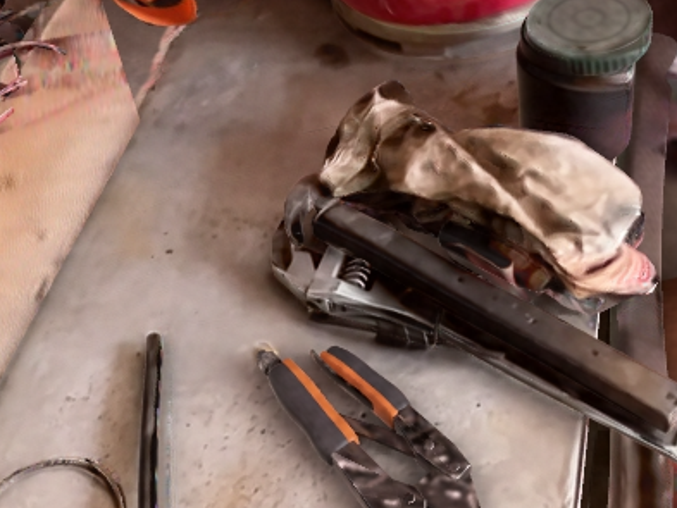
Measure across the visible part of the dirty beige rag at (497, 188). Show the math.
Real span ≈ 25.0 cm
Edge pixels: (342, 117), (647, 257)
Apparent span = √((647 − 342)² + (257 − 117)²) = 336 px
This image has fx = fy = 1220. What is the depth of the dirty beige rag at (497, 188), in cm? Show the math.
Distance from the camera = focal length × real span / apparent span = 1220 × 25.0 / 336 = 90.8 cm
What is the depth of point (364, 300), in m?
0.872
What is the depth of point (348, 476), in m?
0.769
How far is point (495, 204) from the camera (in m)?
0.847
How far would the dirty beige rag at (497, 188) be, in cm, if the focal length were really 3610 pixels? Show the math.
Distance from the camera = focal length × real span / apparent span = 3610 × 25.0 / 336 = 268.6 cm
